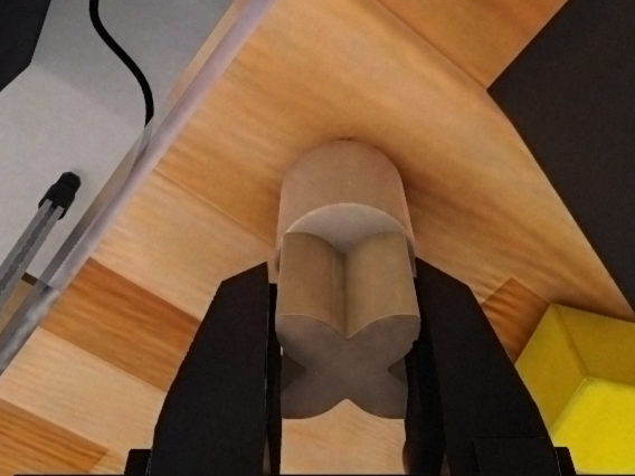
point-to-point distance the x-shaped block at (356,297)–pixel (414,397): 2.0 centimetres.
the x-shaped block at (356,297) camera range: 12.3 centimetres.
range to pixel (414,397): 11.4 centimetres.
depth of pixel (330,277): 12.6 centimetres.
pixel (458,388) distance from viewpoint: 10.6 centimetres.
